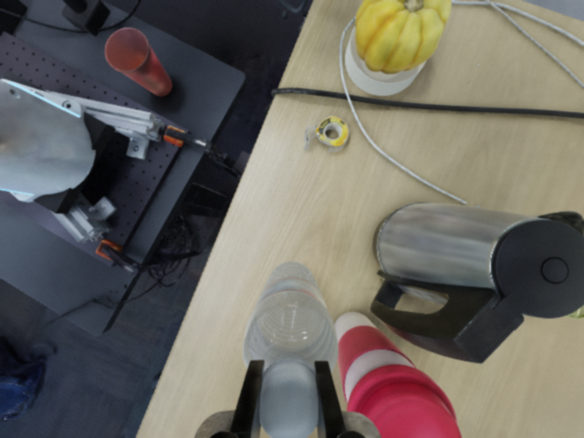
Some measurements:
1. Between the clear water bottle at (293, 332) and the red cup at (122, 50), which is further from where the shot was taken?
The red cup
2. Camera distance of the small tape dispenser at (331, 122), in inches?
13.2 inches
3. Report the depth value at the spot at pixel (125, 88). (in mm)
416 millimetres
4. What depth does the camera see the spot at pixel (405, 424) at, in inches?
6.5 inches
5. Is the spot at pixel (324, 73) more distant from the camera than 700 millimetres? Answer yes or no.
No
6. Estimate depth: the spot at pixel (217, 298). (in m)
0.349 metres
